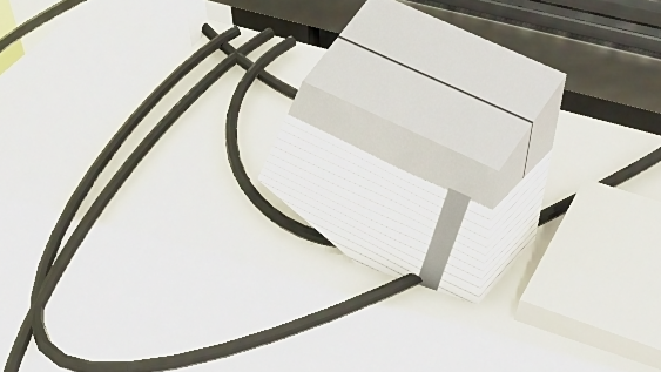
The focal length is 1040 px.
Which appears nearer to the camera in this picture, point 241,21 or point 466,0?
point 466,0

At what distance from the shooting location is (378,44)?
33.2cm

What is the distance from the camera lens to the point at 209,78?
451mm

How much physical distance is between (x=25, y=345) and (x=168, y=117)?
0.122 meters

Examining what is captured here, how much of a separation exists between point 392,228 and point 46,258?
0.413 feet

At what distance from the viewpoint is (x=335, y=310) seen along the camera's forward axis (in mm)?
352

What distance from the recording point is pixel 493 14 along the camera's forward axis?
0.458m

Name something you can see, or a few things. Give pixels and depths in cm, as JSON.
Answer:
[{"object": "cables", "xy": [170, 363], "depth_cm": 33.9}]

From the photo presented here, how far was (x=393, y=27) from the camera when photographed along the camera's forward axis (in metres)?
0.334

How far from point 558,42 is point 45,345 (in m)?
0.247

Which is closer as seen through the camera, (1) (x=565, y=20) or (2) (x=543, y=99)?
(2) (x=543, y=99)

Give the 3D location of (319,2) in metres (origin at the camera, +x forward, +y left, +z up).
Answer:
(0.496, 0.005, 0.087)

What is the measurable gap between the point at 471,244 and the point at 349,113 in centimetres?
5.9

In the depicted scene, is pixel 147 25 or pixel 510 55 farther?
pixel 147 25

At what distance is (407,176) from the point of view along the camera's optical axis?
333 millimetres

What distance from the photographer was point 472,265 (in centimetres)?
34.6

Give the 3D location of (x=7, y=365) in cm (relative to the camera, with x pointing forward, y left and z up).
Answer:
(34.1, 10.5, -5.9)

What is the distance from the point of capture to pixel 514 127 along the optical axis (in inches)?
12.55
